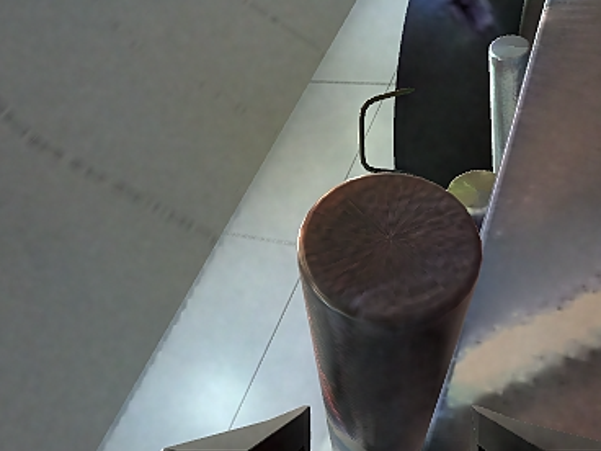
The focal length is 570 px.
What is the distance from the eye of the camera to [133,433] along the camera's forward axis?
1.698 metres

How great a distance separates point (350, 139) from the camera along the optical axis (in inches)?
83.44

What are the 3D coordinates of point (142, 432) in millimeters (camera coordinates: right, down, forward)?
(-429, 576, 1690)

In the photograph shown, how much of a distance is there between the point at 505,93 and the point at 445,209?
288mm

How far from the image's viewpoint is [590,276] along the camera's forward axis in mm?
239

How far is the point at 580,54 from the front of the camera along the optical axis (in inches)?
12.64

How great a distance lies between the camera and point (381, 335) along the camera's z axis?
99 millimetres

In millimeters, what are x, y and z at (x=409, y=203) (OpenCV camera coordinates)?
(21, -4, 110)

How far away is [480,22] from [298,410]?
66.8 cm

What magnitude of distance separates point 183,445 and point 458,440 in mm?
134

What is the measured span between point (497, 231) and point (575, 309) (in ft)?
0.179

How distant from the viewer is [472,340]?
0.794 ft

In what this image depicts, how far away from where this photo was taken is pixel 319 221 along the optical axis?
0.109 meters

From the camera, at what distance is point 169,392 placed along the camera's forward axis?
173.7 cm

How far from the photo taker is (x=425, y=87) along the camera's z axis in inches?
27.78

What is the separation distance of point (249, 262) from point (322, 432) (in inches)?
25.27

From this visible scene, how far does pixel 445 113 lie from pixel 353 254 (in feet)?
2.139

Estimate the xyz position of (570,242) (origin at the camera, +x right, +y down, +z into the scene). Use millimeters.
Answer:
(126, 8, 252)
